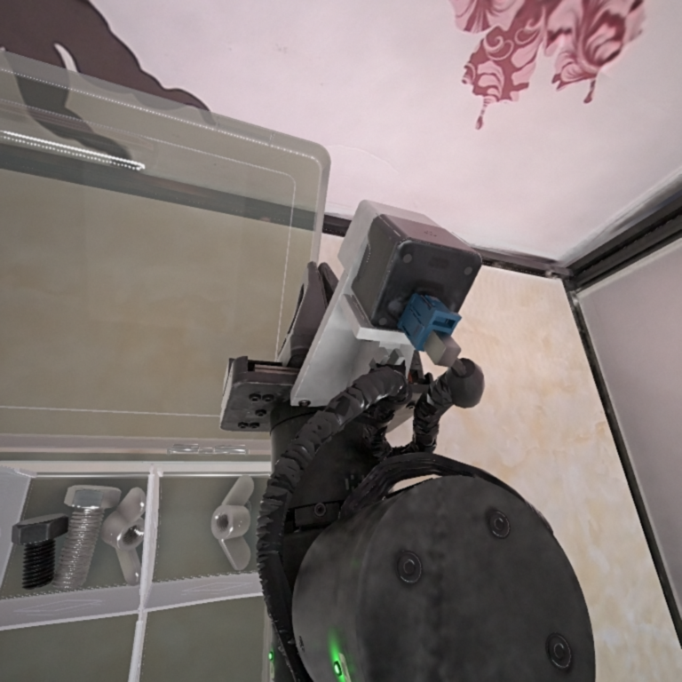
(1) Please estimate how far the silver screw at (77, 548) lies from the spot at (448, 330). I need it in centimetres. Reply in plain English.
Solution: A string stretched from the silver screw at (77, 548) to the spot at (448, 330) would measure 22.6 cm.
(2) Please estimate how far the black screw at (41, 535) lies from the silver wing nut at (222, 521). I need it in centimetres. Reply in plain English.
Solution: A string stretched from the black screw at (41, 535) to the silver wing nut at (222, 521) would measure 9.2 cm.
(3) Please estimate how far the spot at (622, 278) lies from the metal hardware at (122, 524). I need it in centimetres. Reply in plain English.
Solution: A string stretched from the spot at (622, 278) to the metal hardware at (122, 524) would measure 59.0 cm.
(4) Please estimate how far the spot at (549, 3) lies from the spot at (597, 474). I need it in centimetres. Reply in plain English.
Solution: A string stretched from the spot at (549, 3) to the spot at (597, 474) would measure 40.0 cm.
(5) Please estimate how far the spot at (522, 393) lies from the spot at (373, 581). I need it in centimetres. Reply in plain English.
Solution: A string stretched from the spot at (522, 393) to the spot at (373, 581) would measure 35.2 cm.
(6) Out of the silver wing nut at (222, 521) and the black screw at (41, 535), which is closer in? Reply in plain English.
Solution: Comparing how far the silver wing nut at (222, 521) and the black screw at (41, 535) are from the camera, the nearer is the black screw.
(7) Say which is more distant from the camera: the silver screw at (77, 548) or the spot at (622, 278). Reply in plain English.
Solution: For the silver screw at (77, 548) versus the spot at (622, 278), the deeper object is the spot at (622, 278).
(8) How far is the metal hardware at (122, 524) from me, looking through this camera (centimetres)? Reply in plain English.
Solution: Judging by eye, the metal hardware at (122, 524) is 20.8 cm from the camera.
